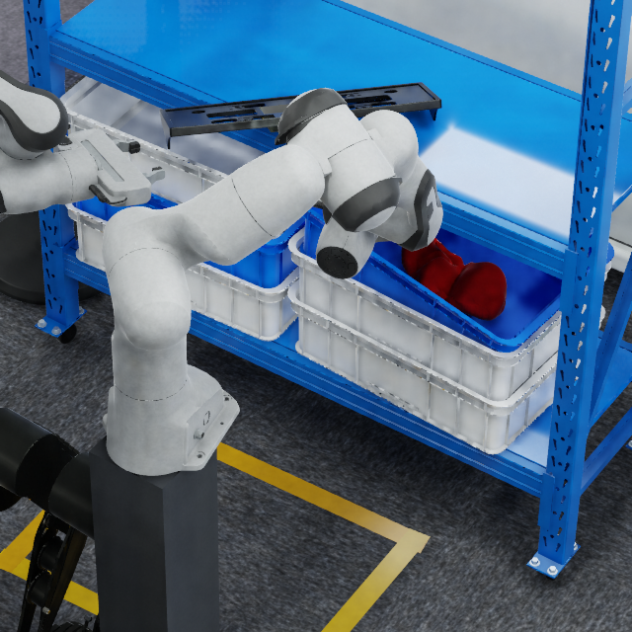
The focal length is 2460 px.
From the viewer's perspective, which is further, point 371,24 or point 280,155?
point 371,24

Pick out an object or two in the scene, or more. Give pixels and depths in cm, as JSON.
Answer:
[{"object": "white bin", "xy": [460, 402], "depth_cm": 449.5}]

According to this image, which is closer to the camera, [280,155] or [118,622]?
[280,155]

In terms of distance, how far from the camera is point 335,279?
14.852 ft

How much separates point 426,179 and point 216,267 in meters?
1.028

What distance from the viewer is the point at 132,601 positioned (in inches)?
154.60

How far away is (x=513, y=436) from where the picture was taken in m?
4.546

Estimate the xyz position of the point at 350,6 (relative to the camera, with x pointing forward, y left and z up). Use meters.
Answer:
(4.670, -0.065, 0.587)

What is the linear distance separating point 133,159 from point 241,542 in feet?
2.492

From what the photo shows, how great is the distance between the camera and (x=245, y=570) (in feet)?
15.294

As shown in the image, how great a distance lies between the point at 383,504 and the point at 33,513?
2.232 ft

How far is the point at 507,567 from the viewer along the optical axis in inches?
184.17

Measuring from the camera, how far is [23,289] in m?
5.215

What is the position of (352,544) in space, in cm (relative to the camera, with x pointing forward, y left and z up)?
(471.6, -6.9, -43.8)

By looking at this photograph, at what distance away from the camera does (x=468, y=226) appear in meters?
4.227

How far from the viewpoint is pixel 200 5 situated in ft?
15.301

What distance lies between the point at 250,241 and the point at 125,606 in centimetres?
76.8

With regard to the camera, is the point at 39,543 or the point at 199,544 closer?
the point at 199,544
